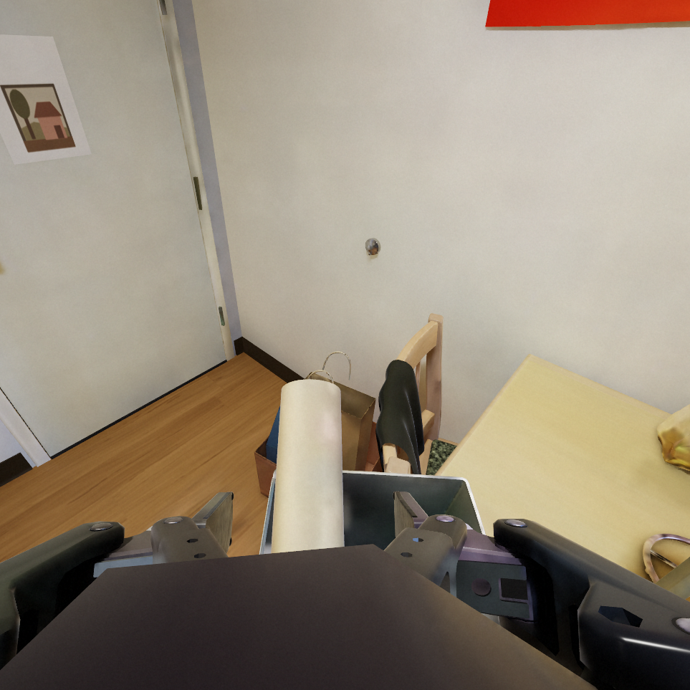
In the left-right direction, how far is the spot at pixel x=339, y=470 from the fingers?
Right 0.6 inches
L/R offset to the spot at pixel x=296, y=466 from the tips?
Left 0.5 inches
Forward distance along the tool axis, fingertips to the spot at pixel x=339, y=470?
A) 1.7 inches B) 3.6 inches
B) 3.6 inches
How far are the fingers' ends from the cardboard tube at x=314, y=419?
A) 6.7 inches B) 3.8 inches
B) 3.8 inches
